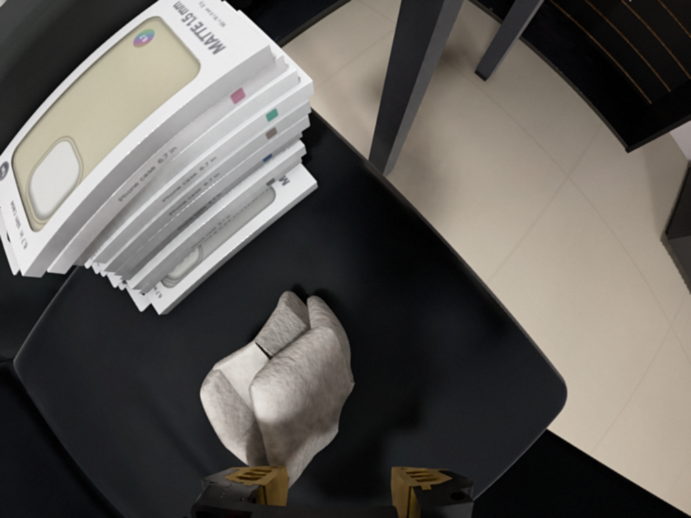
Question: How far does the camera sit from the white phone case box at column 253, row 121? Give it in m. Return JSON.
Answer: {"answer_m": 0.182}

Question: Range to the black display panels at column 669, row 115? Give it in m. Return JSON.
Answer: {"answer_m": 0.606}

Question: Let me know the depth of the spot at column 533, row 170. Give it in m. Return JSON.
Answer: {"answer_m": 0.765}

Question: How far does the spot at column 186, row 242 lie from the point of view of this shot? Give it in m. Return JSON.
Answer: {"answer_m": 0.240}

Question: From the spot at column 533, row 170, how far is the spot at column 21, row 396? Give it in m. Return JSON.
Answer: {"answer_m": 1.058}

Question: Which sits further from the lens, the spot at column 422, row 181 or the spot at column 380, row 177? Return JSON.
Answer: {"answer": "spot at column 422, row 181"}

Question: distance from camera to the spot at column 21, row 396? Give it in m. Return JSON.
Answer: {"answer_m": 0.251}

